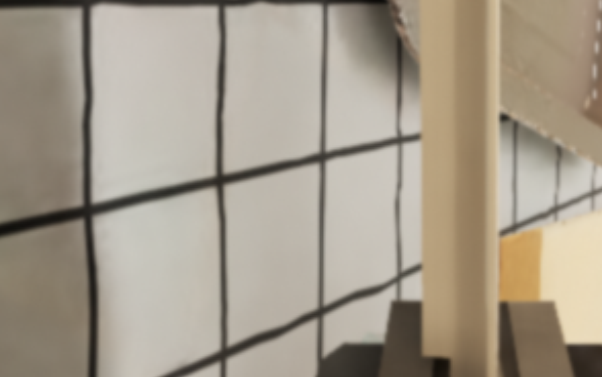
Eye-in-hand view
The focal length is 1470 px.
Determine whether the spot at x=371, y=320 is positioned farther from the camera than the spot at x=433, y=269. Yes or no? Yes.
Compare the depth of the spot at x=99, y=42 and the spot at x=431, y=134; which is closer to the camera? spot at x=431, y=134
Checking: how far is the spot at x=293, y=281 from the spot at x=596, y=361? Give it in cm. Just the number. 20.1
